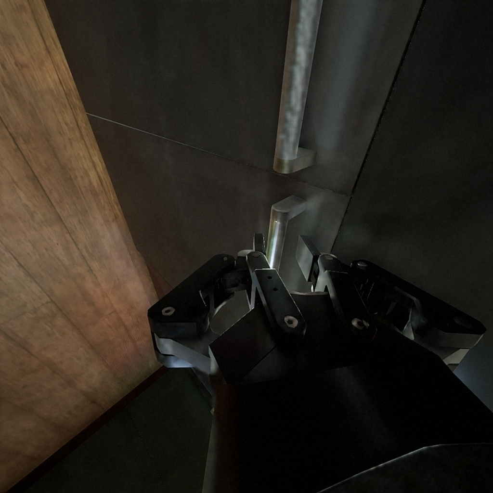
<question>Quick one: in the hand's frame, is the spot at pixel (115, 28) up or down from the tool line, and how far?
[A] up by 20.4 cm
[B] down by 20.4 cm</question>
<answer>A</answer>
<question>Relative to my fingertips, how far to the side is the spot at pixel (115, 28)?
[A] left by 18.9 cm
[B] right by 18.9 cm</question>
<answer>A</answer>
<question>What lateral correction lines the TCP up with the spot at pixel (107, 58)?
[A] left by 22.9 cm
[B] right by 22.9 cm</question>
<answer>A</answer>
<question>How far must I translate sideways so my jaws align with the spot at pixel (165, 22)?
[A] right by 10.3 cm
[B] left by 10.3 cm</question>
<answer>B</answer>
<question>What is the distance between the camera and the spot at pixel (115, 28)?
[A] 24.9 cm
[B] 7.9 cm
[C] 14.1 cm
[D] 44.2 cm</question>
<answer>A</answer>
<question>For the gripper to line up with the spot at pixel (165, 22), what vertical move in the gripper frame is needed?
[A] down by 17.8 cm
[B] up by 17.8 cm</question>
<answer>B</answer>
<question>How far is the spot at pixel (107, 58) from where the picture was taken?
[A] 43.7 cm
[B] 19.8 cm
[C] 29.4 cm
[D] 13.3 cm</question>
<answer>C</answer>
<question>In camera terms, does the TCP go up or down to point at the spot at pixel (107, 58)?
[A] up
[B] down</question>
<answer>A</answer>
